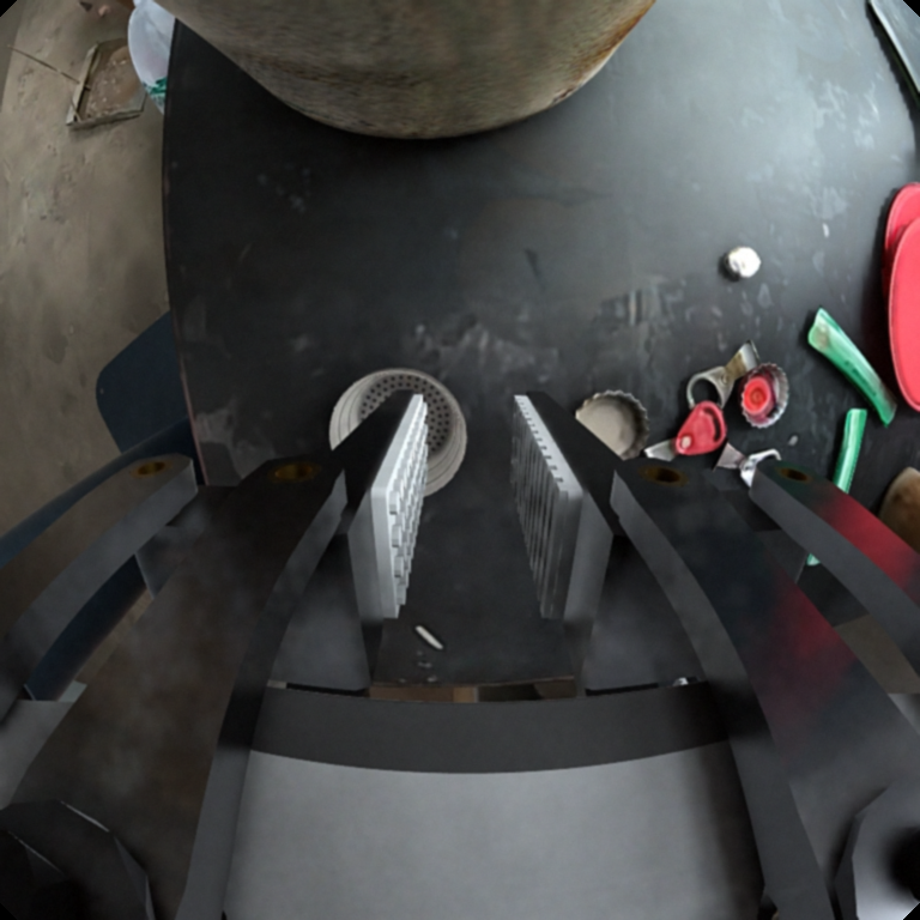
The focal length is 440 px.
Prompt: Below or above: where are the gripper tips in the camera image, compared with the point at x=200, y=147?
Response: Below.

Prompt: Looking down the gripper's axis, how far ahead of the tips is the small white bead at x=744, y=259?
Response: Approximately 40 millimeters.

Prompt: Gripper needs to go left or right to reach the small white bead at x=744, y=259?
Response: Right.

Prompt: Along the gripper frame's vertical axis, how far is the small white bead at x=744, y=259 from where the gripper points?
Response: Up 56 millimeters.

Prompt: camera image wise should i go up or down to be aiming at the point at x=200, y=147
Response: Up.

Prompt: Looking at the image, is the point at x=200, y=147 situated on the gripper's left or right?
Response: Left.

